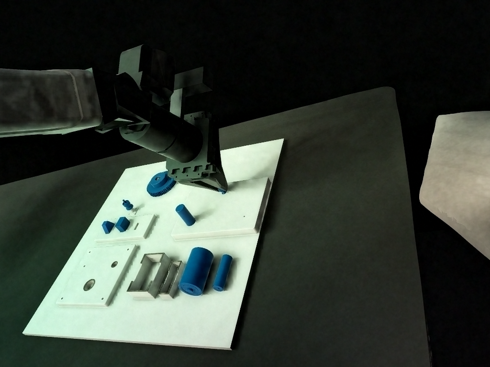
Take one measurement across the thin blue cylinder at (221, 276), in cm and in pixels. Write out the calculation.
Real span: about 5.1 cm
Edges: (217, 290), (228, 254)
Span in the image = sqrt((228 - 217)^2 + (290 - 254)^2) = 38 px
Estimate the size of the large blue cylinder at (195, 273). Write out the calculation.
Real span: about 6.5 cm
Edges: (188, 294), (204, 248)
Span in the image = sqrt((204 - 188)^2 + (294 - 248)^2) = 49 px
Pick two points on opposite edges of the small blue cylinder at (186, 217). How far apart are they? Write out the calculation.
Real span: about 3.9 cm
Edges: (178, 205), (192, 224)
Span in the image = sqrt((192 - 178)^2 + (224 - 205)^2) = 24 px
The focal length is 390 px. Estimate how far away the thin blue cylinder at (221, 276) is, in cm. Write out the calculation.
Depth = focal length * real span / span in the image = 390 * 5.1 / 38 = 52.3 cm
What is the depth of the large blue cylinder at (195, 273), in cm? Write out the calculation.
Depth = focal length * real span / span in the image = 390 * 6.5 / 49 = 51.7 cm
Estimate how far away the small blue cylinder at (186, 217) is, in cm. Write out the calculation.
Depth = focal length * real span / span in the image = 390 * 3.9 / 24 = 63.4 cm
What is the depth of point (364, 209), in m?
0.523
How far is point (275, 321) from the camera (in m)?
0.460
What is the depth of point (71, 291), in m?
0.632
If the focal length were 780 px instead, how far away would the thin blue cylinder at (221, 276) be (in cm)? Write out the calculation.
Depth = focal length * real span / span in the image = 780 * 5.1 / 38 = 104.7 cm
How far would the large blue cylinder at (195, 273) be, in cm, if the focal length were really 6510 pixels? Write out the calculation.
Depth = focal length * real span / span in the image = 6510 * 6.5 / 49 = 863.6 cm
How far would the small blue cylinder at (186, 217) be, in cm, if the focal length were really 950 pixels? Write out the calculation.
Depth = focal length * real span / span in the image = 950 * 3.9 / 24 = 154.4 cm
